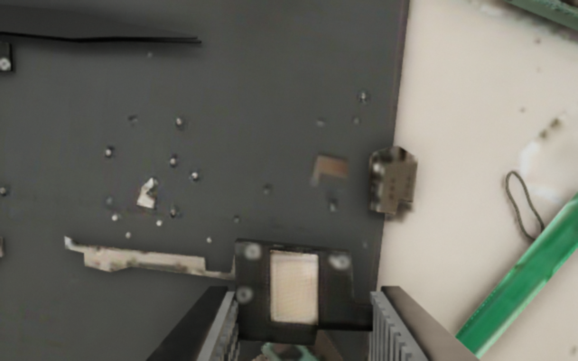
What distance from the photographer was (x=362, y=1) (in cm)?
13.6

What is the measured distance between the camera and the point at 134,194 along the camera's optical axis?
140 millimetres

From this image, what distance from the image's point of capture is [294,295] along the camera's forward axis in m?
0.100

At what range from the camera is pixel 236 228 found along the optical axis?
140 mm

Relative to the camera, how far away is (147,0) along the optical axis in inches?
5.44

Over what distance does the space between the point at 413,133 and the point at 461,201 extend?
28mm

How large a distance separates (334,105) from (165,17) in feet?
0.205

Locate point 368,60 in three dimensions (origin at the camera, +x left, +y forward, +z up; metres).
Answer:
(-0.026, 0.137, 0.039)

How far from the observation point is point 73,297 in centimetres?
14.2

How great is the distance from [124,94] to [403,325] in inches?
4.39

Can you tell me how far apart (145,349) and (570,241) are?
0.460 ft

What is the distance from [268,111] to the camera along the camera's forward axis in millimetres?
138

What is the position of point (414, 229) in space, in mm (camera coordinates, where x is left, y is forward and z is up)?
(-42, 141, -16)

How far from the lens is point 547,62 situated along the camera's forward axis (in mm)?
138

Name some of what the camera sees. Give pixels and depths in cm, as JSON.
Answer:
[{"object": "small metallic block", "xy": [383, 177], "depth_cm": 13.4}, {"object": "black module", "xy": [275, 280], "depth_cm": 10.0}, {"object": "black tweezers", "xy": [53, 31], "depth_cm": 13.4}, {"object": "long metal bracket", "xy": [97, 256], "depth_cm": 13.9}]
